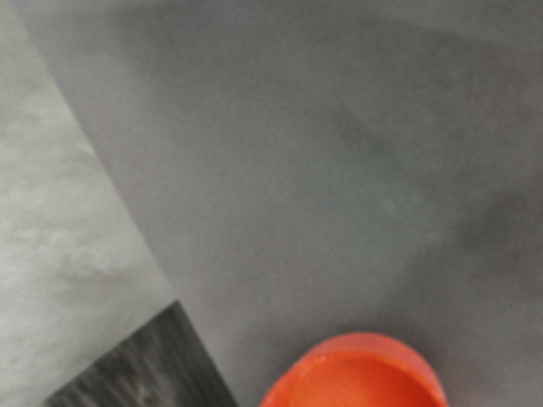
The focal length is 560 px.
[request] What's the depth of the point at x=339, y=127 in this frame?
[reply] 0.202 metres
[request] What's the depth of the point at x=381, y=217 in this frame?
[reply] 0.186 metres
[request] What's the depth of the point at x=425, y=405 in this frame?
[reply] 0.157 metres
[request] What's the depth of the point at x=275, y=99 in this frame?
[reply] 0.216 metres
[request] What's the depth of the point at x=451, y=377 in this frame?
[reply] 0.161 metres
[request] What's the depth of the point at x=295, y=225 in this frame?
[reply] 0.200 metres
